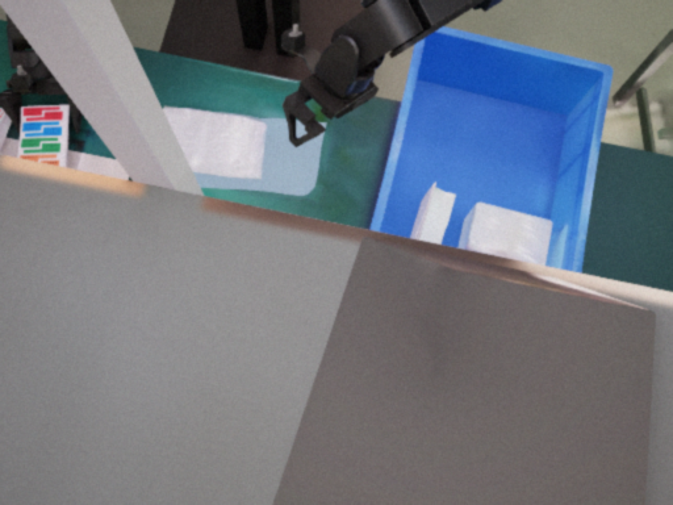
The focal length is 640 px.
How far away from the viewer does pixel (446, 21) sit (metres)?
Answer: 0.787 meters
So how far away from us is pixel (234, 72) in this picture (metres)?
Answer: 1.255 meters
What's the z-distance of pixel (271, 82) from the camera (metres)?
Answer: 1.253 meters
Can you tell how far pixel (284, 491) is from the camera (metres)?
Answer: 0.538 meters
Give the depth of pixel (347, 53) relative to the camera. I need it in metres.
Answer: 0.806 meters
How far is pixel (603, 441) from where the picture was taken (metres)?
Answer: 0.534 meters
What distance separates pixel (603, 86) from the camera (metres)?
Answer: 1.092 meters
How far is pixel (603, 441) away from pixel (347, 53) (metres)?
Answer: 0.533 meters
